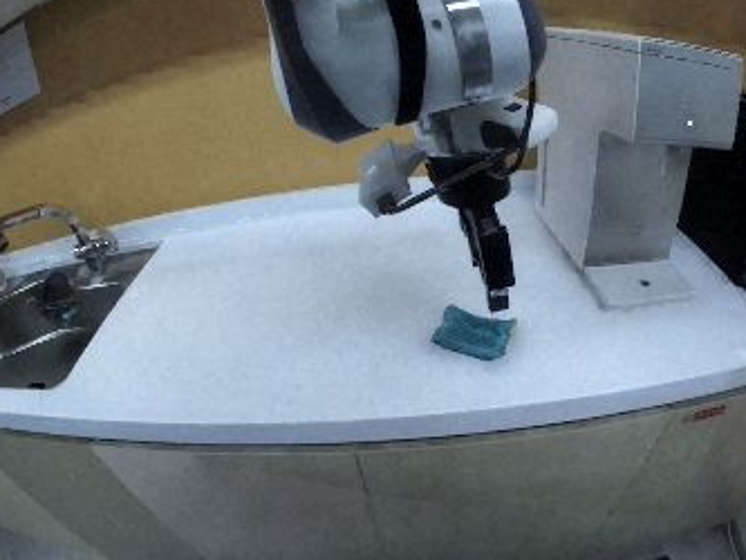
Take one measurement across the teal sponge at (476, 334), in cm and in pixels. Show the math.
Physical size ~ 9.1 cm
Edge pixels: (441, 327), (508, 341)
Apparent size = sqrt((508 - 441)**2 + (341 - 327)**2) = 68 px
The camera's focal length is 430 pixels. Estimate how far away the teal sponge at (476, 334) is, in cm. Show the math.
Distance = focal length * physical size / apparent size = 430 * 9.1 / 68 = 57.5 cm
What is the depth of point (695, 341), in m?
0.500
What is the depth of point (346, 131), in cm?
25.4
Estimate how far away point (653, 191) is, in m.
0.553
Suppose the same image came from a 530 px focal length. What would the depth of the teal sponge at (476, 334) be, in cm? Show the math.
Distance = focal length * physical size / apparent size = 530 * 9.1 / 68 = 70.9 cm
